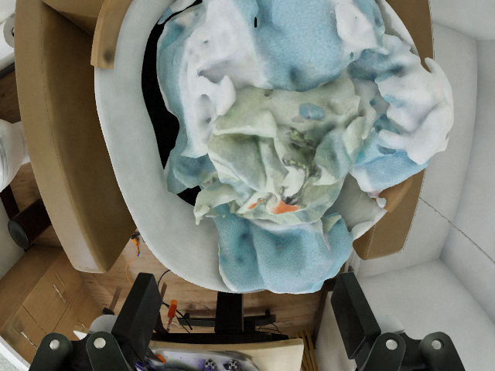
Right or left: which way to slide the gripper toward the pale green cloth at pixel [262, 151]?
right
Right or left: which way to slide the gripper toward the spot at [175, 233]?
left
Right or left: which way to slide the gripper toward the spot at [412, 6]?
right
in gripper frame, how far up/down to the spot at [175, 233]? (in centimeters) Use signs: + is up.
-9.6
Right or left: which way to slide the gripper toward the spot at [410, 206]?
right
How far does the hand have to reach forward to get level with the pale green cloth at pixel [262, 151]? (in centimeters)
11.7
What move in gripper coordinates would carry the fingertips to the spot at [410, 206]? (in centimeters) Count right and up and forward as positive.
[31.3, -9.4, 24.9]
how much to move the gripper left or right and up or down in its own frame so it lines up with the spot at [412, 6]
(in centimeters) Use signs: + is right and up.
[26.7, 26.5]
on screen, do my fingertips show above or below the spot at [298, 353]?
above
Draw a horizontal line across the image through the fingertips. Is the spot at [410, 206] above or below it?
above
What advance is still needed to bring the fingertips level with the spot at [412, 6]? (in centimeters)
23.8
